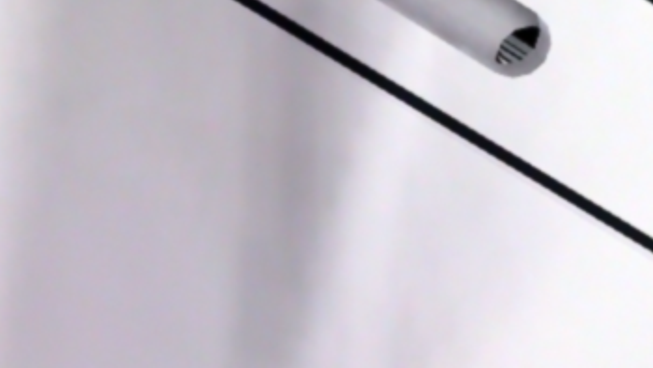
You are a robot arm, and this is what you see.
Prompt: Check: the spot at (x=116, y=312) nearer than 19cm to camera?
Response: Yes.

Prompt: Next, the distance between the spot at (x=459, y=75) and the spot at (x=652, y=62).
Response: 1.4cm.

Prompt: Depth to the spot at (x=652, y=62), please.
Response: 11.5cm.

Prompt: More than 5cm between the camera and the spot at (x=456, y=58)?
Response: Yes.

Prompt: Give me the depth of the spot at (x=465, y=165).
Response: 11.7cm.

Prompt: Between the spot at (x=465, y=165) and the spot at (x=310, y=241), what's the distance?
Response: 1.4cm.

